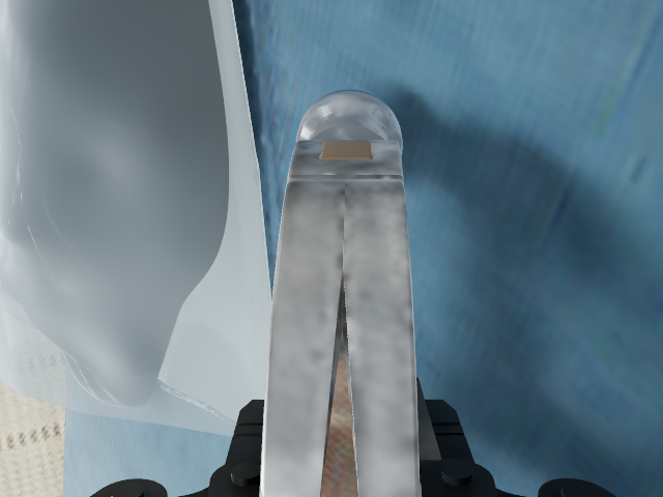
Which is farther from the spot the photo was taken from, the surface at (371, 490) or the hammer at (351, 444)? hammer at (351, 444)
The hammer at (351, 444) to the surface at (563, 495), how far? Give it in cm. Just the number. 4.3
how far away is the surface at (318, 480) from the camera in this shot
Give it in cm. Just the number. 10.6
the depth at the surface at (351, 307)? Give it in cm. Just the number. 11.3
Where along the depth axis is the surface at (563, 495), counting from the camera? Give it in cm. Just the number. 12.0
